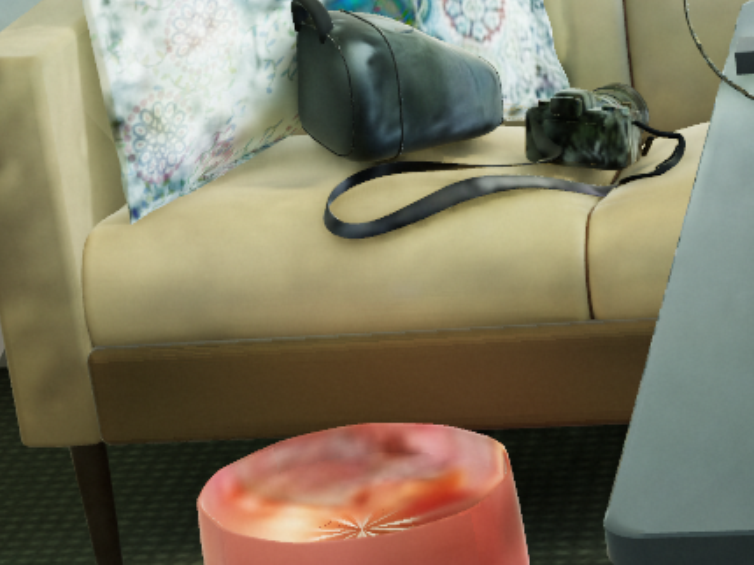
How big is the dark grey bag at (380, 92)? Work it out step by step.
Physical size ≈ 24.9 cm
Endpoints: (298, 67), (495, 128)
Apparent size = √((495 − 298)² + (128 − 67)²) = 206 px
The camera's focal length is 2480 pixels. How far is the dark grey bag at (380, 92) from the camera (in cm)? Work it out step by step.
Distance = focal length × physical size / apparent size = 2480 × 24.9 / 206 = 299.8 cm
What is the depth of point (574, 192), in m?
2.842
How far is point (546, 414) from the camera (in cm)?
279.5
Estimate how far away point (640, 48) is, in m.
3.189
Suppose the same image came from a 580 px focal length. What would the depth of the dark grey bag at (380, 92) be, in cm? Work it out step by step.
Distance = focal length × physical size / apparent size = 580 × 24.9 / 206 = 70.1 cm
